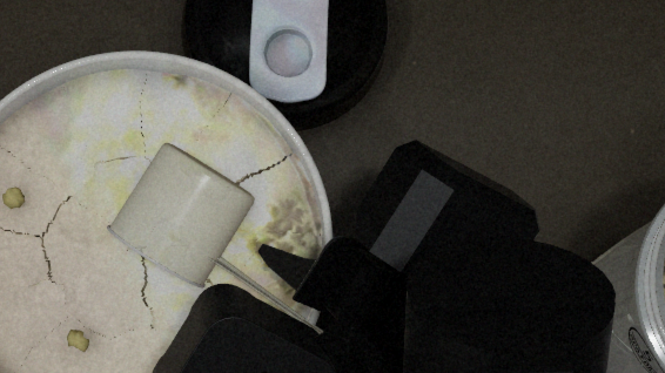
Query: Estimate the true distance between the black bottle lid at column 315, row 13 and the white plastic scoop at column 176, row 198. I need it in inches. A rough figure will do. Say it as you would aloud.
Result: five inches
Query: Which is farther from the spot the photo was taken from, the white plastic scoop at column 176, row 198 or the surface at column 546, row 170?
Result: the surface at column 546, row 170
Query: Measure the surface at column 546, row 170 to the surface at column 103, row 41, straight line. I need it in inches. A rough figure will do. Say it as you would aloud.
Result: nine inches
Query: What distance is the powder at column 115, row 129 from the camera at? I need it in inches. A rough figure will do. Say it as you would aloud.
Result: twenty-five inches
